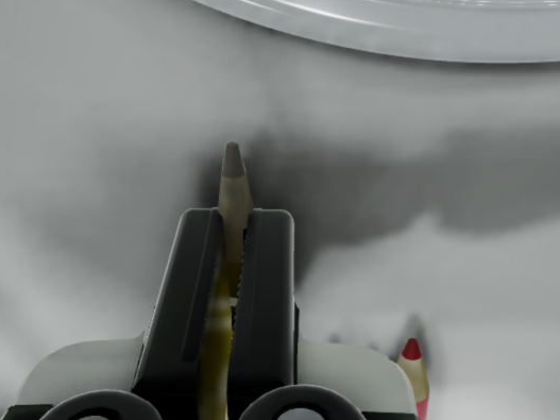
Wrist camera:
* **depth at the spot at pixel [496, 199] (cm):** 9.6
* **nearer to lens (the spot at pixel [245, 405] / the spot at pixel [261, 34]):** spot at pixel [245, 405]
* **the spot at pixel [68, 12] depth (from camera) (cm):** 8.4
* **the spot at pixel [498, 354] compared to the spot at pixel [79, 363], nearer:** spot at pixel [79, 363]
